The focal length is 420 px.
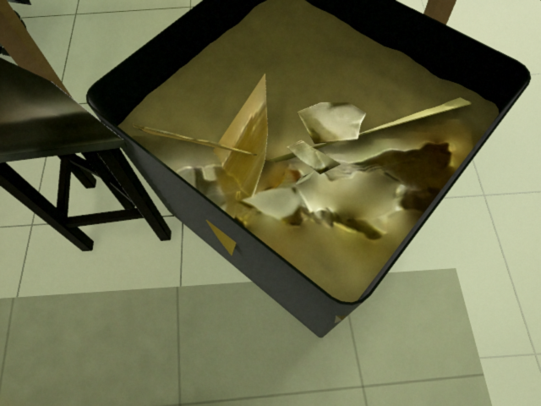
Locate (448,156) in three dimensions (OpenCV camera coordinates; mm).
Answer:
(333, -88, 789)

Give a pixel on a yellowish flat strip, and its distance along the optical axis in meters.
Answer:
(455, 102), 0.831 meters

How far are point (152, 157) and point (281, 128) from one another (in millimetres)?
269

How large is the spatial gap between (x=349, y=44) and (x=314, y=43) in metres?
0.081

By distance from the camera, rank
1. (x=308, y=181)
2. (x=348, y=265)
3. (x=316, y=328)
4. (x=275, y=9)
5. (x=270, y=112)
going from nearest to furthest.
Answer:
(x=348, y=265) → (x=308, y=181) → (x=270, y=112) → (x=316, y=328) → (x=275, y=9)

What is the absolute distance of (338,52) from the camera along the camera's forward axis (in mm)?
917

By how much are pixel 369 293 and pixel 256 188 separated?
291mm

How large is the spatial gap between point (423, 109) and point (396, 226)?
0.268m

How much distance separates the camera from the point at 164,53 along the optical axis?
847mm

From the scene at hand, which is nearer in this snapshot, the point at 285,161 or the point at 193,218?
the point at 285,161

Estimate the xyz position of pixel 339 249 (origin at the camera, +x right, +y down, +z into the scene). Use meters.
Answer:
(0.117, 0.080, 0.716)

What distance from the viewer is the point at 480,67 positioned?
80.9 centimetres

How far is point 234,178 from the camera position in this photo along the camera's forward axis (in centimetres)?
77.8

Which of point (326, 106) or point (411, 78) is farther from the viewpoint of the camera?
point (411, 78)

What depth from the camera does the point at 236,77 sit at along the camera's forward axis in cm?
88.9

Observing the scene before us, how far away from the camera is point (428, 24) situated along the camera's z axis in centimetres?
82.0

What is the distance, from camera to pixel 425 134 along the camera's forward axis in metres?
0.811

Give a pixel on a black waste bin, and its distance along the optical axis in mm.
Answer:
(449, 58), 841 mm

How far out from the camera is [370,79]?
88.3 cm

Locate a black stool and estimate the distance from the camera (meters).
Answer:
(31, 107), 0.737 meters
